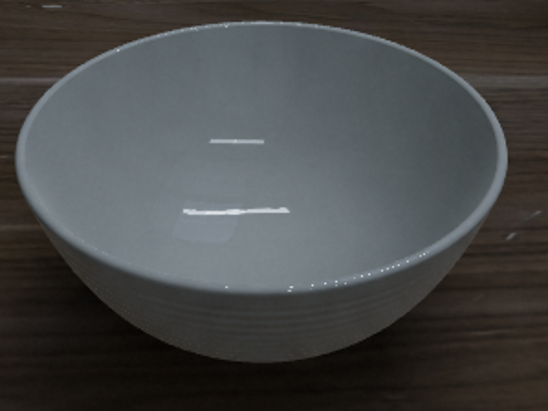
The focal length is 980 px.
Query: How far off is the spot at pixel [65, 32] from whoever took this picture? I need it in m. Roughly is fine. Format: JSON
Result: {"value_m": 0.48}
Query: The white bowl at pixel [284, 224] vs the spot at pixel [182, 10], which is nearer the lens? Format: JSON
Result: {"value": "white bowl at pixel [284, 224]"}
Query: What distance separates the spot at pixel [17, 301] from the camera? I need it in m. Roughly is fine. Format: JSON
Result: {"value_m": 0.32}
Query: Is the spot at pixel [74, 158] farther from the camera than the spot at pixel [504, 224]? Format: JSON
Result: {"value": false}
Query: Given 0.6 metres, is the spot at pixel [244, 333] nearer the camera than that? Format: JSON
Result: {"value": true}
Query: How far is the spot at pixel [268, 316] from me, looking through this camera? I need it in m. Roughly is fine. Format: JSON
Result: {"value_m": 0.24}
